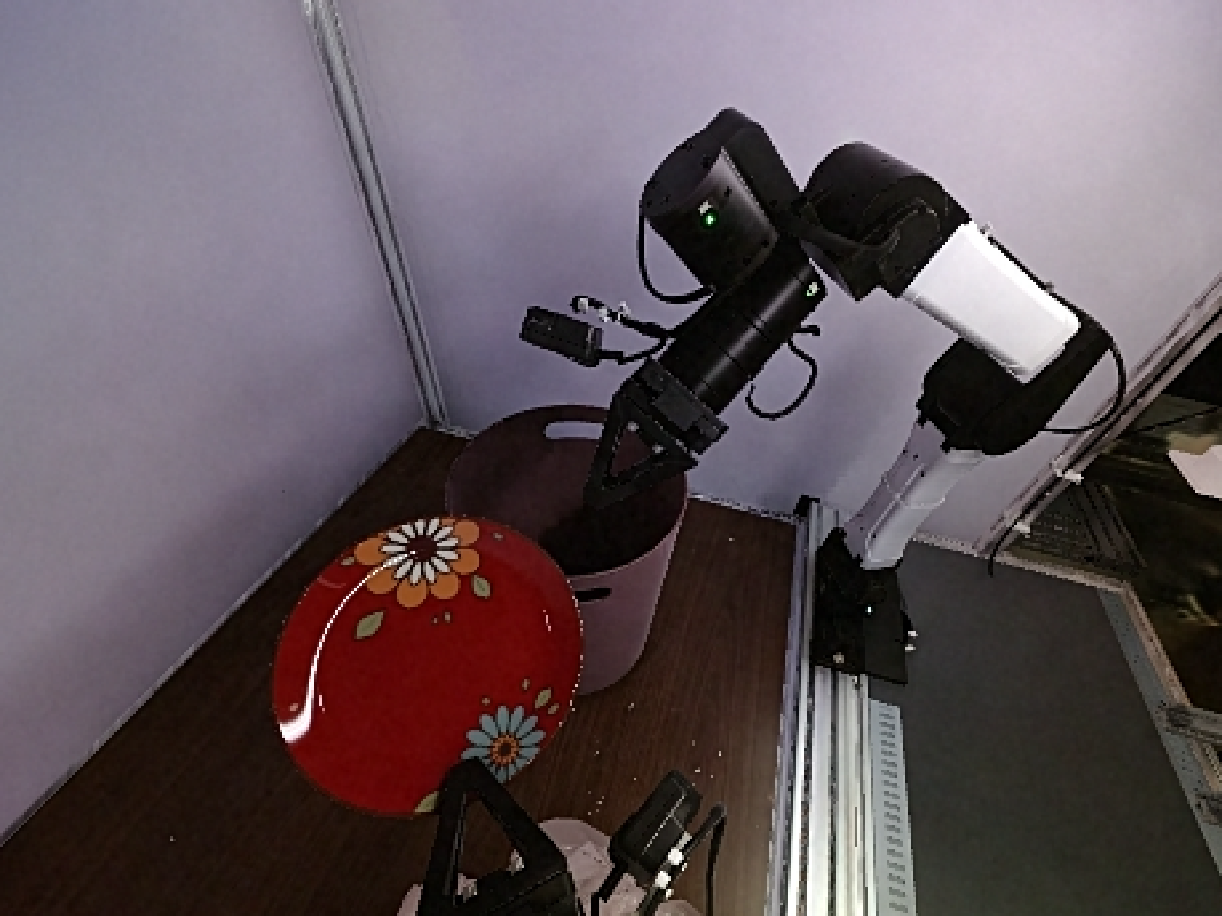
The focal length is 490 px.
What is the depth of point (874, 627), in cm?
70.5
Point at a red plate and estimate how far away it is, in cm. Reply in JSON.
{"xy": [461, 619], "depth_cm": 29.7}
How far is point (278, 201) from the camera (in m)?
0.573
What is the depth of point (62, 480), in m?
0.449
